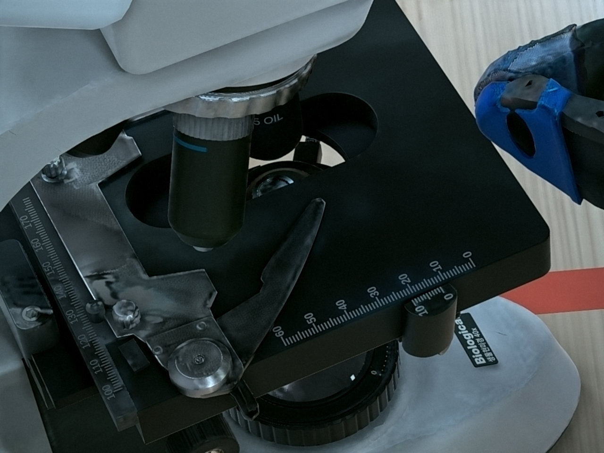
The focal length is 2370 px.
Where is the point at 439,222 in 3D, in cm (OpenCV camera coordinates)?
(4.1, -0.1, 69.8)

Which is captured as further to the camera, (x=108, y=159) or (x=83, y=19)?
(x=108, y=159)

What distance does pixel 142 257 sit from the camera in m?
0.701

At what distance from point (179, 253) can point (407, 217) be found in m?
0.068

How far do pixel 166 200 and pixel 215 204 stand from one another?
0.068m

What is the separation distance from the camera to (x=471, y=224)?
696 millimetres

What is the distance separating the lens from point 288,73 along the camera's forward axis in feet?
2.126

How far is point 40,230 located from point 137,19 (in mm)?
131

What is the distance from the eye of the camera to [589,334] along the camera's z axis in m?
0.896

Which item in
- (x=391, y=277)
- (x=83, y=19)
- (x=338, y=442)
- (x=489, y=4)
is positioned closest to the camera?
(x=83, y=19)

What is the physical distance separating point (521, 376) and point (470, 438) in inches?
1.21

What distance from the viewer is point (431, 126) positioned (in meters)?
0.721

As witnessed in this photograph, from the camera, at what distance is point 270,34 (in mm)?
625

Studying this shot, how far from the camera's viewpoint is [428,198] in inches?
27.72

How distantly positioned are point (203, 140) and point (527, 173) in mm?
316

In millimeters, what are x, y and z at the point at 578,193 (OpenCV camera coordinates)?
(67, -8, 576)

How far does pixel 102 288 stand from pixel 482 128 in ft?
0.519

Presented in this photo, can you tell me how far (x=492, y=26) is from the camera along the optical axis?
3.280ft

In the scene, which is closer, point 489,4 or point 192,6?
point 192,6

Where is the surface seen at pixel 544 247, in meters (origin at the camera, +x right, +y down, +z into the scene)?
(0.071, 0.006, 0.692)

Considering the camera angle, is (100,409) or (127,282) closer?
(127,282)

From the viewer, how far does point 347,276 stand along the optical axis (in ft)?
2.260

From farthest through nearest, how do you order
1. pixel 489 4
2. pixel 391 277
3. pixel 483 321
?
1. pixel 489 4
2. pixel 483 321
3. pixel 391 277
